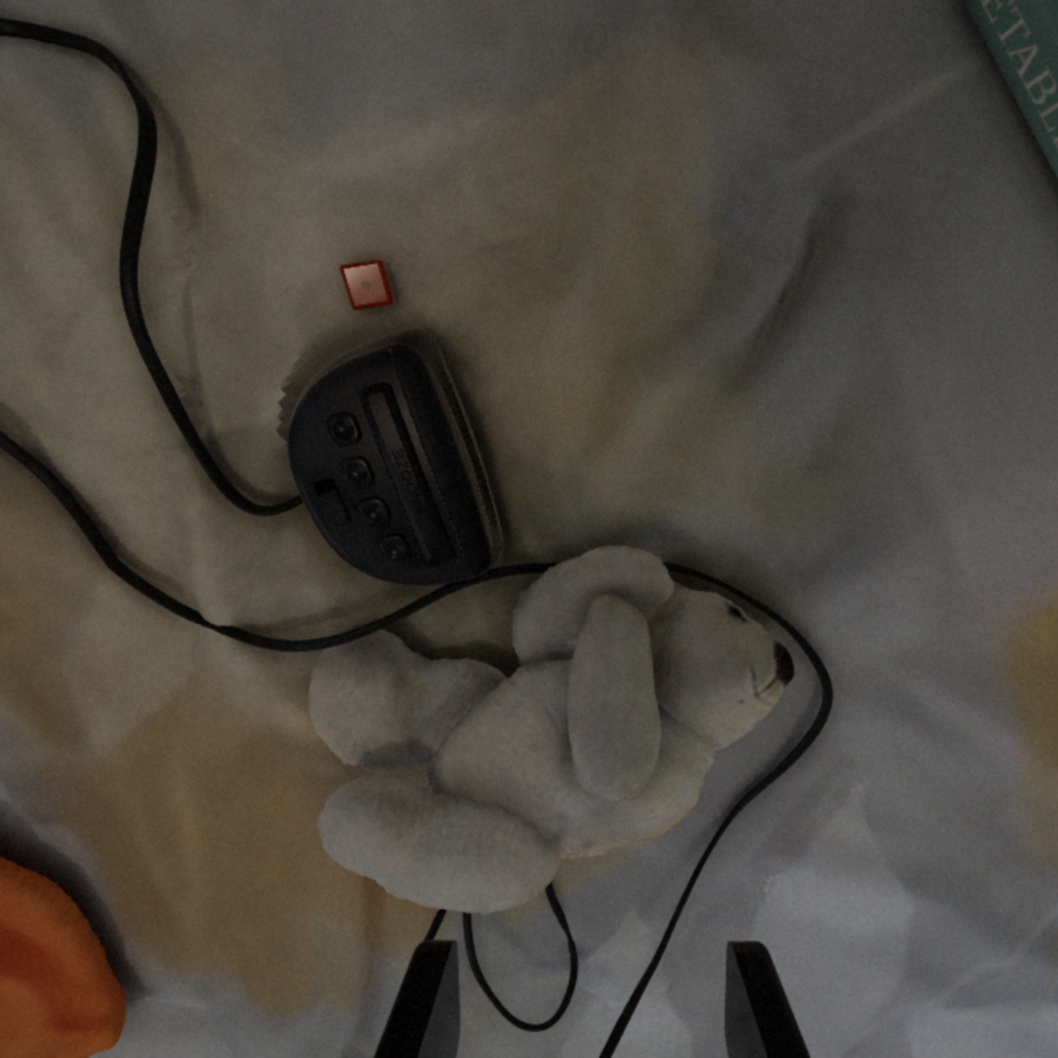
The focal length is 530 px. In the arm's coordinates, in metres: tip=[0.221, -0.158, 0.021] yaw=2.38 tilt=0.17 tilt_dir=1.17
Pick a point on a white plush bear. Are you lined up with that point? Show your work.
White plush bear: at (526, 752)
Going straight down, the gripper lands at: (578, 736)
Gap right in the picture ≈ -0.019 m
Gap up in the picture ≈ -0.025 m
Picture right, in the arm's axes = (cos(yaw), sin(yaw)) = (cos(2.38), sin(2.38)) = (-0.724, 0.690)
Picture up, in the arm's axes = (-sin(yaw), cos(yaw)) = (-0.690, -0.724)
Move = gap right × picture right + gap up × picture up = -0.019 × (-0.724, 0.690) + (-0.025) × (-0.690, -0.724) = (0.031, 0.005) m
New position = tip + move = (0.221, -0.158) + (0.031, 0.005) = (0.252, -0.153) m
Length of the move = √(0.031² + 0.005²) = 0.031 m
Lined up (within 0.02 m)? 0.031 ≥ 0.02, so no
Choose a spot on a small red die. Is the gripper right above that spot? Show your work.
Small red die: at (360, 288)
Going straight down, the gripper lands at: (578, 736)
Gap right in the picture ≈ -0.078 m
Gap up in the picture ≈ 0.144 m
Picture right, in the arm's axes = (cos(yaw), sin(yaw)) = (cos(2.38), sin(2.38)) = (-0.724, 0.690)
Picture up, in the arm's axes = (-sin(yaw), cos(yaw)) = (-0.690, -0.724)
Move = gap right × picture right + gap up × picture up = -0.078 × (-0.724, 0.690) + 0.144 × (-0.690, -0.724) = (-0.043, -0.158) m
New position = tip + move = (0.221, -0.158) + (-0.043, -0.158) = (0.178, -0.316) m
Length of the move = √((-0.043)² + (-0.158)²) = 0.164 m
Lined up (within 0.02 m)? 0.164 ≥ 0.02, so no
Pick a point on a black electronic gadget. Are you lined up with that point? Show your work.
Black electronic gadget: at (329, 447)
Going straight down, the gripper lands at: (578, 736)
Gap right in the picture ≈ -0.087 m
Gap up in the picture ≈ 0.088 m
Picture right, in the arm's axes = (cos(yaw), sin(yaw)) = (cos(2.38), sin(2.38)) = (-0.724, 0.690)
Picture up, in the arm's axes = (-sin(yaw), cos(yaw)) = (-0.690, -0.724)
Move = gap right × picture right + gap up × picture up = -0.087 × (-0.724, 0.690) + 0.088 × (-0.690, -0.724) = (0.002, -0.124) m
New position = tip + move = (0.221, -0.158) + (0.002, -0.124) = (0.223, -0.282) m
Length of the move = √(0.002² + (-0.124)²) = 0.124 m
Lined up (within 0.02 m)? 0.124 ≥ 0.02, so no
